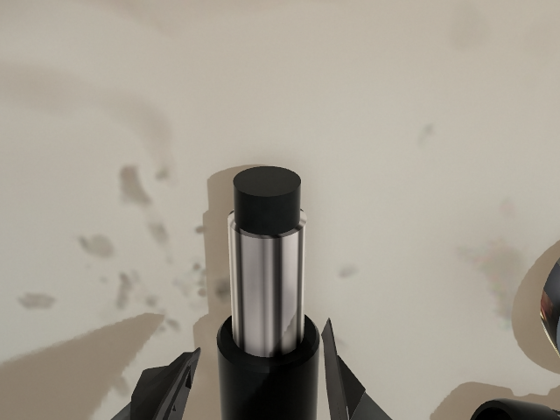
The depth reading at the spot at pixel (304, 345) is 0.134 metres.
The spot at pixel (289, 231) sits 0.119 metres from the camera.
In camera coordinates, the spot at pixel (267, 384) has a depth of 0.129 metres.
